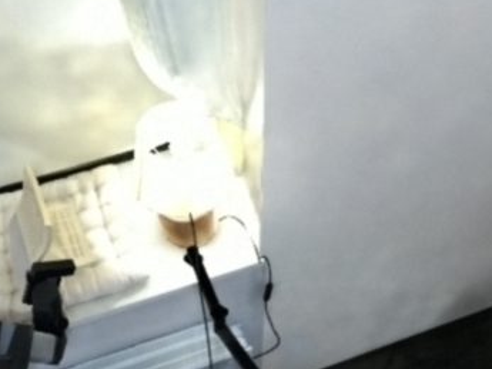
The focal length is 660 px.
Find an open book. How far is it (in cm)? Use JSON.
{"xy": [32, 215], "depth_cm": 156.5}
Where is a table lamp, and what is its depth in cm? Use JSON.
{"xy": [188, 187], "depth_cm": 152.2}
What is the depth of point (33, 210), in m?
1.560
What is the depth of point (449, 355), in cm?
222.5
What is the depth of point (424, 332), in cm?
229.5
